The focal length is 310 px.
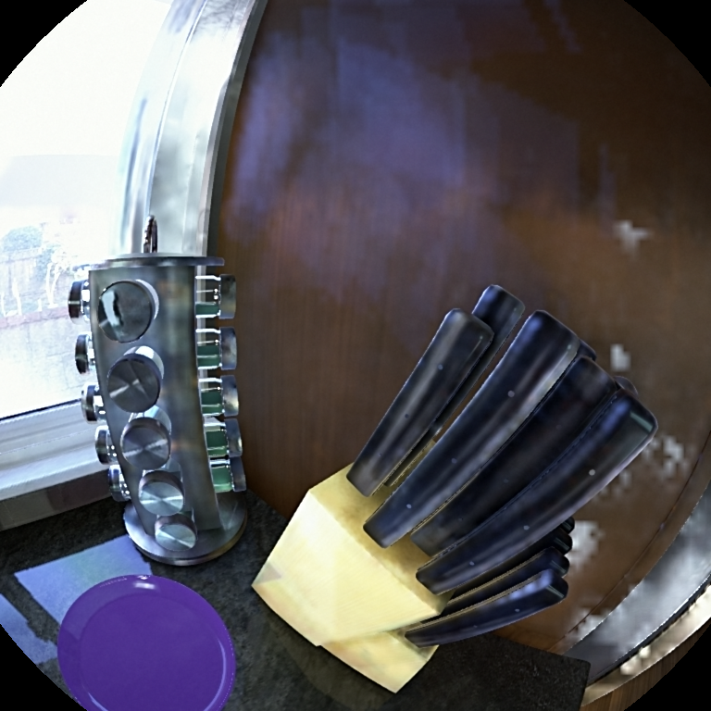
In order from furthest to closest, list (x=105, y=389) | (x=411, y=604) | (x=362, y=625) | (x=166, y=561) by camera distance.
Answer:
(x=166, y=561) > (x=105, y=389) > (x=362, y=625) > (x=411, y=604)

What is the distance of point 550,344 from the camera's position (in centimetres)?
7.3

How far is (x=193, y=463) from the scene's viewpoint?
0.274m

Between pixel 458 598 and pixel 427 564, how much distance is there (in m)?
0.048

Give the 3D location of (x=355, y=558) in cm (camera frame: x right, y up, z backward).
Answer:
(0.0, -10.0, -12.9)

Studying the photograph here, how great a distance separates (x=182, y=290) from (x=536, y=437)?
266mm

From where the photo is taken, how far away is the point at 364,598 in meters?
0.132

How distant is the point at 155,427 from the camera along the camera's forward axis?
0.689 ft

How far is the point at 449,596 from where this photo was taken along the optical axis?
112mm

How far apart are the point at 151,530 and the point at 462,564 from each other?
0.350m

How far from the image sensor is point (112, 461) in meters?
0.263

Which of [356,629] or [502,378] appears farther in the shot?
[356,629]

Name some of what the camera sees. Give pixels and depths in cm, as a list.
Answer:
- knife (530, 590): 8.3 cm
- purple plate (175, 650): 15.4 cm

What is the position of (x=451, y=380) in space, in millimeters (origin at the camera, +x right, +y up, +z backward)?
(36, -9, -111)

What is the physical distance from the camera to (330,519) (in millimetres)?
134

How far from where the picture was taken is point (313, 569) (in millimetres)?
156

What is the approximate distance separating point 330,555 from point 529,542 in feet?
0.341

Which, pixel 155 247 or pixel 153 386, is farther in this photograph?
pixel 155 247
